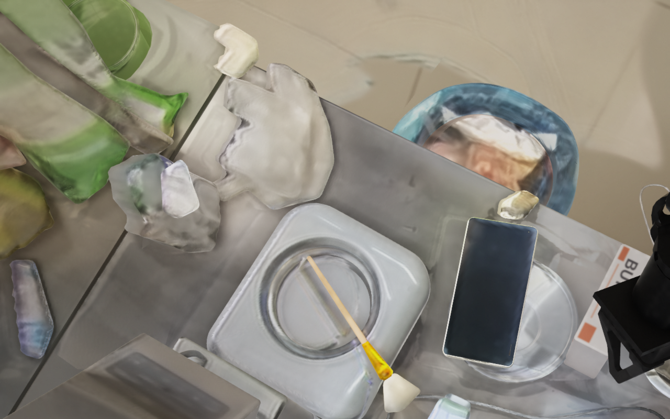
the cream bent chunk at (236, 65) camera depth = 4ft
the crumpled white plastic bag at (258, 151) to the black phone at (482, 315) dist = 1ft
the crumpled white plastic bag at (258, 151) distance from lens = 4ft
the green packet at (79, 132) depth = 4ft
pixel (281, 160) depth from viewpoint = 4ft
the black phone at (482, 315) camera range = 4ft
